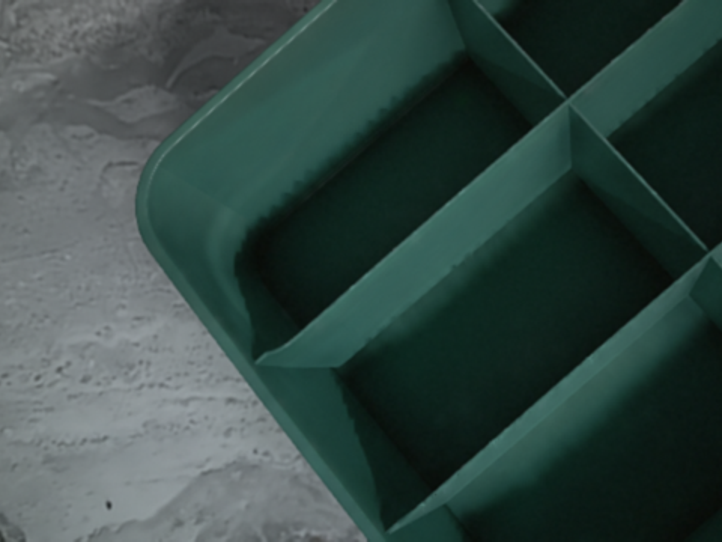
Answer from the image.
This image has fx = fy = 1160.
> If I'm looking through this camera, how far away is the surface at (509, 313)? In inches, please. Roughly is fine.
That's 15 in.
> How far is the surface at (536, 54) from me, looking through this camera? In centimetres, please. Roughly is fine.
It's roughly 40 cm from the lens.
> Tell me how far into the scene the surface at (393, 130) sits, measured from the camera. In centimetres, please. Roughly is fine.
I'd estimate 40 cm.
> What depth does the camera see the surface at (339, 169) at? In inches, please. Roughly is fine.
Depth: 16 in.
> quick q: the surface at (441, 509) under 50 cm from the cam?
Yes
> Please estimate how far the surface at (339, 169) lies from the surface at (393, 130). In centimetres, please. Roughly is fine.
roughly 2 cm
